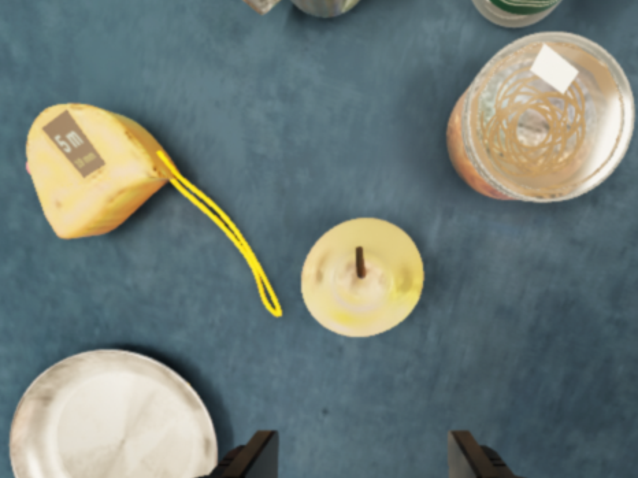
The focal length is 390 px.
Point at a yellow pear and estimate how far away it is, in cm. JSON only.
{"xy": [341, 284], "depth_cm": 17.3}
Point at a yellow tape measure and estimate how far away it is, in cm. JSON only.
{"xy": [81, 151], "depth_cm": 22.7}
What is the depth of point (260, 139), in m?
0.256
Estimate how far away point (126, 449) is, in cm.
27.1
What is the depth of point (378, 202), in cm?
25.9
